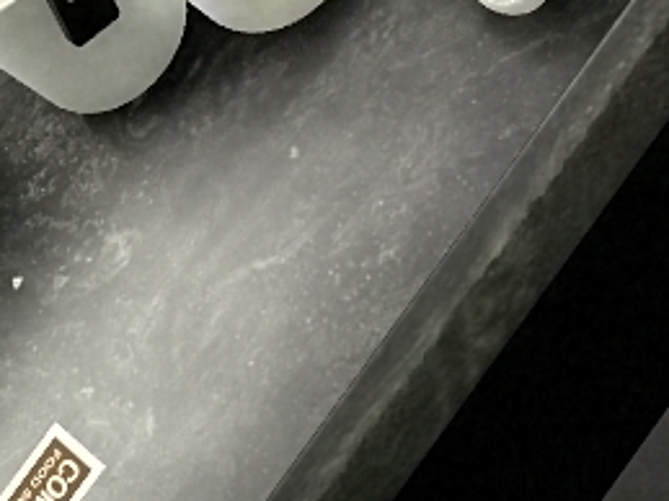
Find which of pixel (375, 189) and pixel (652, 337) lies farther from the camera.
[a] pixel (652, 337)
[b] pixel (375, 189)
[b] pixel (375, 189)
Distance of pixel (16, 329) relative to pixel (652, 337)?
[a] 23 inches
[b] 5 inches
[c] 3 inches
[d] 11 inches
[d] 11 inches
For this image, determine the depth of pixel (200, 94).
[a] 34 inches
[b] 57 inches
[a] 34 inches
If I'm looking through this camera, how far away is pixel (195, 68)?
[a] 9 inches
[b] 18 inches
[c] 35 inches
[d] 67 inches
[c] 35 inches
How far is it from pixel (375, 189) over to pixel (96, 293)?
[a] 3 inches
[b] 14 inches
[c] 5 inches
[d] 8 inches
[c] 5 inches
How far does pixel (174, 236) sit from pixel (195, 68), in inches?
3 inches
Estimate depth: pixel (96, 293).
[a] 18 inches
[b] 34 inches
[b] 34 inches
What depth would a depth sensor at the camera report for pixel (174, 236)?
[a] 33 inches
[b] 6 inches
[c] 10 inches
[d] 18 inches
[a] 33 inches
